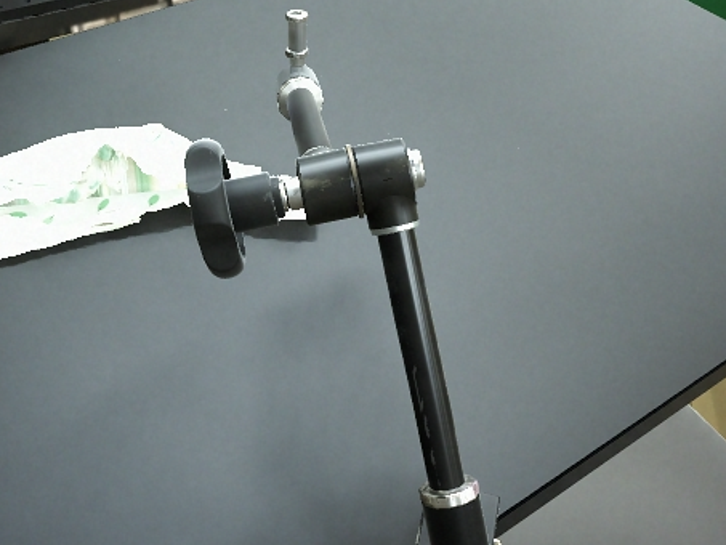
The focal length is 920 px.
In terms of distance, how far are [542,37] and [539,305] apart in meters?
0.425

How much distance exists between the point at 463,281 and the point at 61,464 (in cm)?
34.4

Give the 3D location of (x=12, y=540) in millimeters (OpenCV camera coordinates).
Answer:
(-216, 166, 556)

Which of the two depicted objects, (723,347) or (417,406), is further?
(723,347)

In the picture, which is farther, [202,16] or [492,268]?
[202,16]

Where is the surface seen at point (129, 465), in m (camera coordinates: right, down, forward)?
(-0.155, 0.128, 0.602)

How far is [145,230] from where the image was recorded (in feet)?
2.515

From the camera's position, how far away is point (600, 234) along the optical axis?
812 mm

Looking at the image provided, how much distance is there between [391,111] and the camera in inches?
36.27

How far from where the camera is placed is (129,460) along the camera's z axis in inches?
23.82

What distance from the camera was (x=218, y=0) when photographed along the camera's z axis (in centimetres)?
105.4

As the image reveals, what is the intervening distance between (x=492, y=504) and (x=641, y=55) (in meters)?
0.646

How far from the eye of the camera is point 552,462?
63.7 centimetres

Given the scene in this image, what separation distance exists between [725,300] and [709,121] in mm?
263

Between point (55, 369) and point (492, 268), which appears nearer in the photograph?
point (55, 369)

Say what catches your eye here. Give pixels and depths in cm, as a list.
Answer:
- irregular white fragment (52, 178): 79.7 cm

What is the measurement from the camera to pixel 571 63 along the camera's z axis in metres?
1.014

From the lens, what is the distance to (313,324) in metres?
0.707
